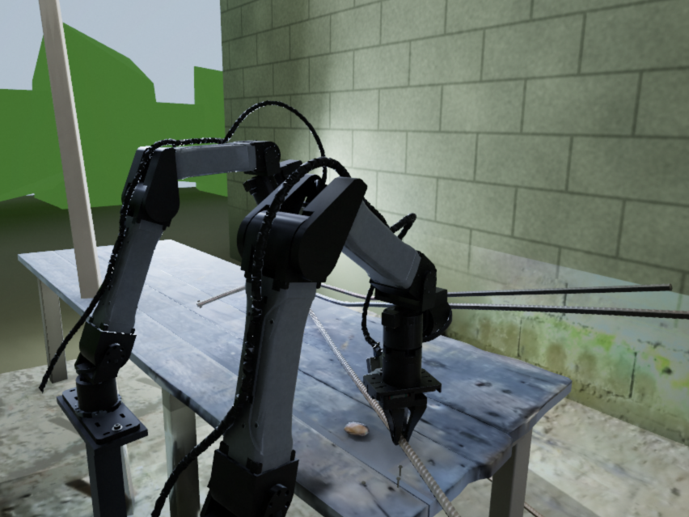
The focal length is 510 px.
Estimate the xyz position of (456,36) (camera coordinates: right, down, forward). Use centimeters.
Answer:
(46.2, -91.4, 209.9)

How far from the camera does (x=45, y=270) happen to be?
174.7cm

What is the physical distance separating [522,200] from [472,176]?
251 millimetres

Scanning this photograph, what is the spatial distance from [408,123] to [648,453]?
157.8 cm

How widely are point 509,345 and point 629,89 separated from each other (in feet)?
3.453

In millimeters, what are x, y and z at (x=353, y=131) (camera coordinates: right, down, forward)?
(49, -671, 2693)

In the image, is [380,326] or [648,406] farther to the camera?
[648,406]

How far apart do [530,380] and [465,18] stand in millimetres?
1578

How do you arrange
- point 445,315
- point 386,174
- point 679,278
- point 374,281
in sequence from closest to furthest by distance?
point 374,281 → point 445,315 → point 679,278 → point 386,174

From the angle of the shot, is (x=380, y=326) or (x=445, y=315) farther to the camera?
(x=380, y=326)

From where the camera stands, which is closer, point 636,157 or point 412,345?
point 412,345

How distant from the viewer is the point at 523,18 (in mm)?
1861

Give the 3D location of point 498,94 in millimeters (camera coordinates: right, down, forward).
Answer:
(599, -639, 1992)

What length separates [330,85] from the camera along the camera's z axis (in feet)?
9.140

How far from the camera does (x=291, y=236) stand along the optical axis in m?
0.493

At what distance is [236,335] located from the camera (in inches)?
49.39

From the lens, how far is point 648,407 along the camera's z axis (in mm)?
1750

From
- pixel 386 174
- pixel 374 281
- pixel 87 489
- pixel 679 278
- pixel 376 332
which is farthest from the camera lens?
pixel 386 174

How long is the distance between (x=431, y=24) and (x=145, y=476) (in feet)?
6.642

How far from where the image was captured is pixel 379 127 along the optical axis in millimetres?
2536

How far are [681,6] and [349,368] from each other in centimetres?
143.1

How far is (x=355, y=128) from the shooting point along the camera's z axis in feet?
8.789

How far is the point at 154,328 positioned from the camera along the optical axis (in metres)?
1.275
